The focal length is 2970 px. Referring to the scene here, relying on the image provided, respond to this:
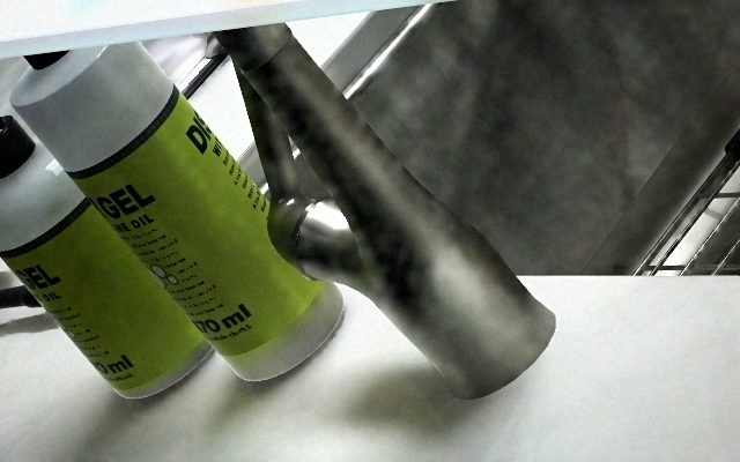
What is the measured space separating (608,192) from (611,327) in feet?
1.726

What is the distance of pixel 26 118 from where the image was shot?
1302 millimetres

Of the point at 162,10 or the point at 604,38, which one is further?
the point at 604,38

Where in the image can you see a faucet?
(437, 256)

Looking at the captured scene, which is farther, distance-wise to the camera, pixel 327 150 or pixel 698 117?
pixel 698 117

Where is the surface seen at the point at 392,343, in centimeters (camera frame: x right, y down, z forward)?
(1.0, 5.0, 131.1)

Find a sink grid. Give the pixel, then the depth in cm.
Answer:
(733, 143), 175.1 cm

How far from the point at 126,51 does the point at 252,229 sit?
0.100 m

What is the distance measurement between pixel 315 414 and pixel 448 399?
86 millimetres

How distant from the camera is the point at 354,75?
5.373 ft

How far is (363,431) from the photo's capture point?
126.2 centimetres

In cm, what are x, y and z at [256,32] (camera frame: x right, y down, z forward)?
(-4.4, -7.7, 115.6)

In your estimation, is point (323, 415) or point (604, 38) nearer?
point (323, 415)

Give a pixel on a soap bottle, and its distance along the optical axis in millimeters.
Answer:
(131,111), 1293 millimeters

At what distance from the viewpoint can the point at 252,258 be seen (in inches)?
52.27

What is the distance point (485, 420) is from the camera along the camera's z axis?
1.205 meters

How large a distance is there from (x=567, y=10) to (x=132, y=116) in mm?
479

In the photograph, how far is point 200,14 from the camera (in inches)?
28.04

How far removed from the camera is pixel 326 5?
670 millimetres

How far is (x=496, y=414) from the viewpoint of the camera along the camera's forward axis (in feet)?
3.949
